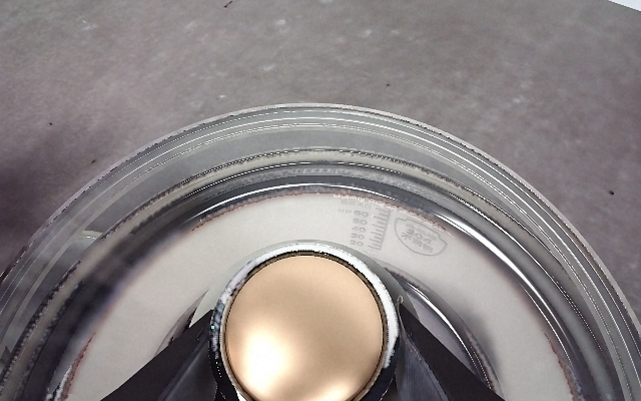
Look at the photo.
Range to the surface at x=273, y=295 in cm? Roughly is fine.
roughly 10 cm
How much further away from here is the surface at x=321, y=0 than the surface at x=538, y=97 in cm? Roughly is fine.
roughly 9 cm
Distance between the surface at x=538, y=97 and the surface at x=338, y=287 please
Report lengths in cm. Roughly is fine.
roughly 40 cm
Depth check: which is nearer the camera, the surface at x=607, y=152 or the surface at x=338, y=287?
the surface at x=338, y=287
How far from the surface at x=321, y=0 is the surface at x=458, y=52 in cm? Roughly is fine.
roughly 18 cm
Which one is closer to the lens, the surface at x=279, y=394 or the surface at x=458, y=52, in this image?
the surface at x=279, y=394
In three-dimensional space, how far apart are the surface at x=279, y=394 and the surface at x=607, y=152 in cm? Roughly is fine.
roughly 41 cm
